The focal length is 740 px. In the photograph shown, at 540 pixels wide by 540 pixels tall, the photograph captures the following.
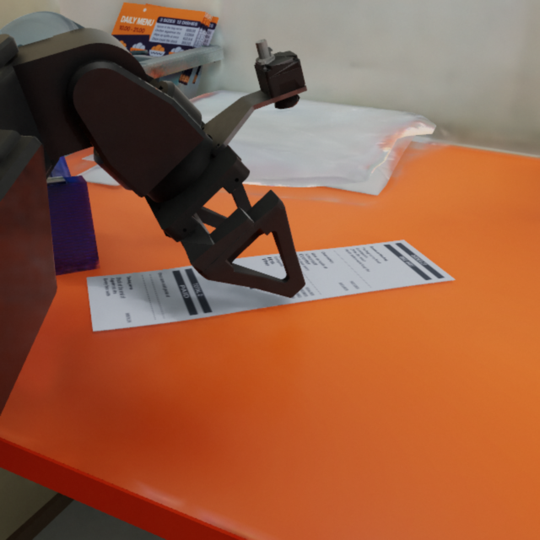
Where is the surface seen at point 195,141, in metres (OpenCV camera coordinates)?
(-0.046, -0.079, 0.450)

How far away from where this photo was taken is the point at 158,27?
40.30 inches

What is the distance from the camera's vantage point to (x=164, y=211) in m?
0.473

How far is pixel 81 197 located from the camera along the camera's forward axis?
1.780 feet

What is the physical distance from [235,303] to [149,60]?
0.496 metres

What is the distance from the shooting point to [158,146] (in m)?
0.444

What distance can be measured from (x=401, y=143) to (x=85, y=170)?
1.169 feet

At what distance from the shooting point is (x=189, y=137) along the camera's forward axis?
44.8cm

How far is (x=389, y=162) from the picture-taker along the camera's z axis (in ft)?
2.623

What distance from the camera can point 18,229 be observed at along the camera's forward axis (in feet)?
0.926

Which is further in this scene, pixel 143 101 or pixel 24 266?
pixel 143 101

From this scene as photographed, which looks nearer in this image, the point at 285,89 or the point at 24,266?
the point at 24,266

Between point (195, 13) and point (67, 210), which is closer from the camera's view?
point (67, 210)

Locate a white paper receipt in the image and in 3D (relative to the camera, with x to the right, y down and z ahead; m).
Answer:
(380, 273), at (0.086, 0.003, 0.568)

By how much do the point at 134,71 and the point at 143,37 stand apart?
2.108ft

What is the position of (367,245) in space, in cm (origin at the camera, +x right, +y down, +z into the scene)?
(8.2, -2.0, 61.6)

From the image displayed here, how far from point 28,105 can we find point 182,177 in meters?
0.104

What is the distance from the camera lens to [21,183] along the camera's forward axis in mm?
283
